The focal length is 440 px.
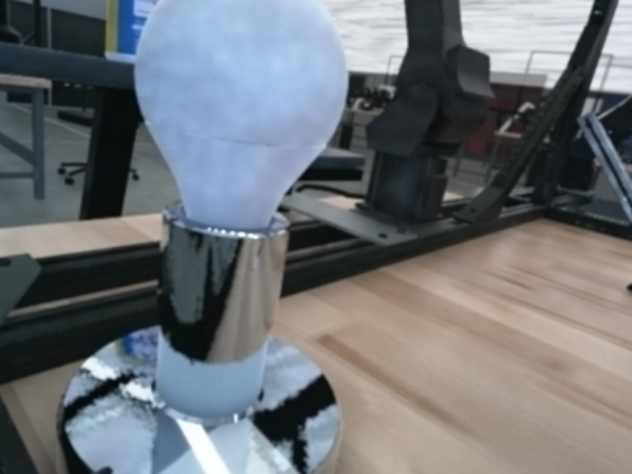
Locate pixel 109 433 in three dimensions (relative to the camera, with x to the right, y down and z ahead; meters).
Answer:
(-0.062, 0.059, 0.128)

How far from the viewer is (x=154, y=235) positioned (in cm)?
35.4

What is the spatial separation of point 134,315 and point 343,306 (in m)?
0.14

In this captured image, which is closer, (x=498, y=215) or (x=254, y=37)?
(x=254, y=37)

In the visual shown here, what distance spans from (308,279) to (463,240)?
24.5 cm

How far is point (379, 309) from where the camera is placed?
0.976 ft

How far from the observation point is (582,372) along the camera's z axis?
0.27 m

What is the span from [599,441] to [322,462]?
5.65 inches

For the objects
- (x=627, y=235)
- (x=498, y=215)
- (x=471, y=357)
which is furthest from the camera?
(x=627, y=235)

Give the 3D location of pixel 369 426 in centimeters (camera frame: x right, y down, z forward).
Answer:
(2.2, 7.8, 18.8)

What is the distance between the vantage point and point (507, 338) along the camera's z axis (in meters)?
0.29

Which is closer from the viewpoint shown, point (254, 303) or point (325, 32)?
point (325, 32)

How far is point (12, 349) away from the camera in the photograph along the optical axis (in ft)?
0.54

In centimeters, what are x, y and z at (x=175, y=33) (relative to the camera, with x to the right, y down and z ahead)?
(-3.2, -4.7, 9.8)

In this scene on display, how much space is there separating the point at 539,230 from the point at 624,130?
0.38 metres

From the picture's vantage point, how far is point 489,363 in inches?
10.13

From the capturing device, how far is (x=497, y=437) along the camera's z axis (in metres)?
0.20

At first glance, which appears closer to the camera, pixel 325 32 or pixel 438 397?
pixel 325 32

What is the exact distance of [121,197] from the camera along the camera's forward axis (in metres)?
1.08

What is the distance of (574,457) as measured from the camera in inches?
7.71

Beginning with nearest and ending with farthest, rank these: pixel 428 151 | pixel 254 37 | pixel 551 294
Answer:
pixel 254 37 → pixel 551 294 → pixel 428 151

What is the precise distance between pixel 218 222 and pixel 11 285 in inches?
5.39

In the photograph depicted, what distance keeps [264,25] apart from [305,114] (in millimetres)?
22
